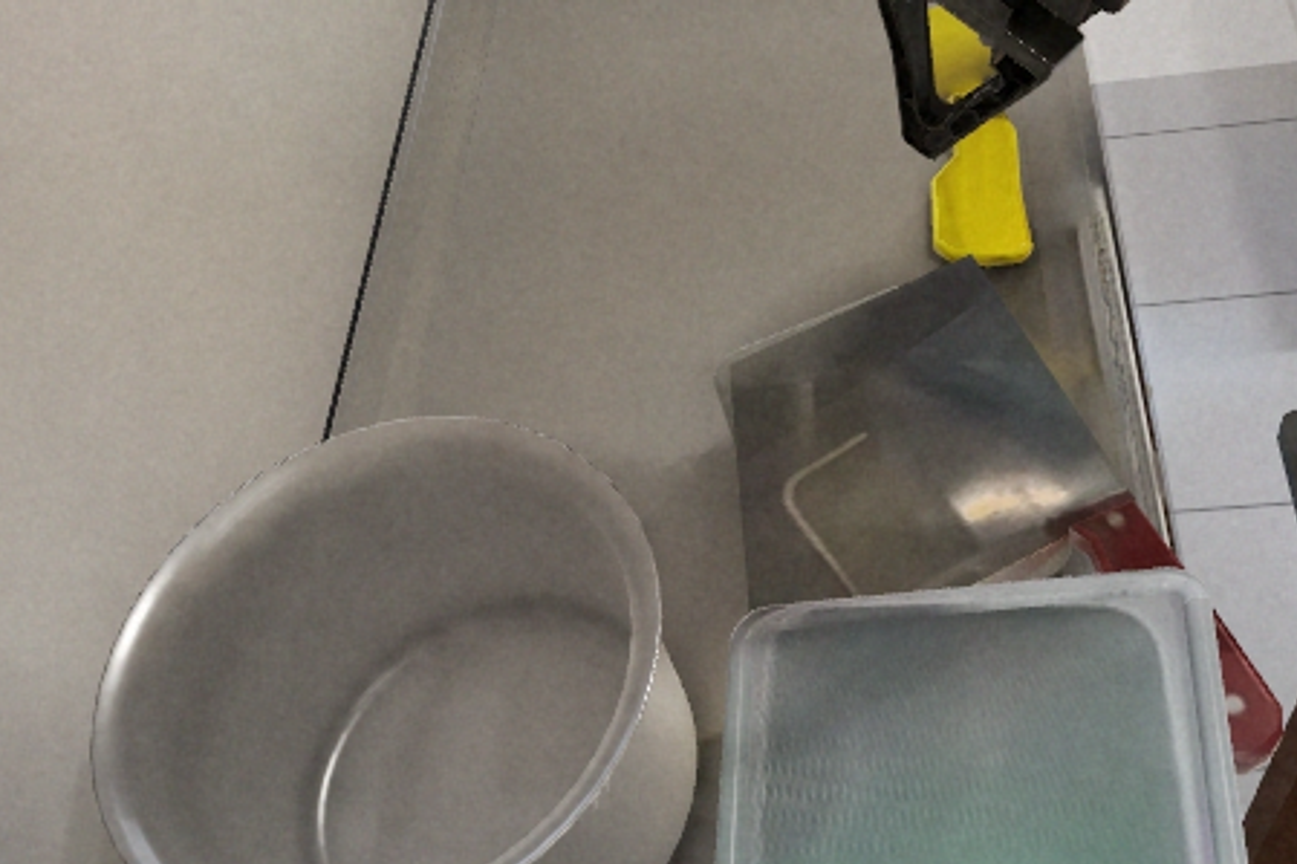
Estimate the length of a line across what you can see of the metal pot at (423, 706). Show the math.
True span ≈ 20.2 cm
Edge pixels: (121, 628), (695, 751)
Apparent span = √((695 - 121)² + (751 - 628)²) = 587 px
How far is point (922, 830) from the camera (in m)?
0.38
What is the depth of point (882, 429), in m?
0.52
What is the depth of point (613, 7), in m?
0.79
